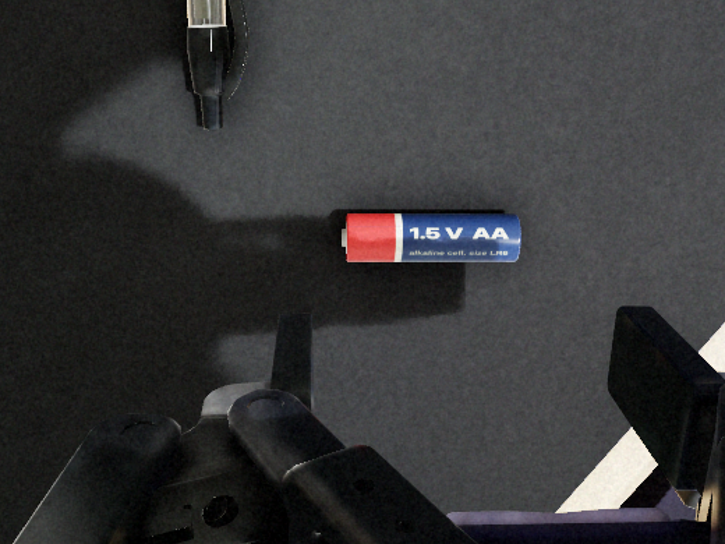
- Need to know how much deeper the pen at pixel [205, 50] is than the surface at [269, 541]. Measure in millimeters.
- I'd say 72 millimetres.
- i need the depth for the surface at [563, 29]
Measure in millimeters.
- Around 207 millimetres.
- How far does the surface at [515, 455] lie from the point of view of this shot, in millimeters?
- The depth is 258 millimetres.
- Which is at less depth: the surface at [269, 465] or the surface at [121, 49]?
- The surface at [269, 465] is nearer the lens.
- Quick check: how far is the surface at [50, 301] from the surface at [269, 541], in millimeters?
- About 140 millimetres apart.
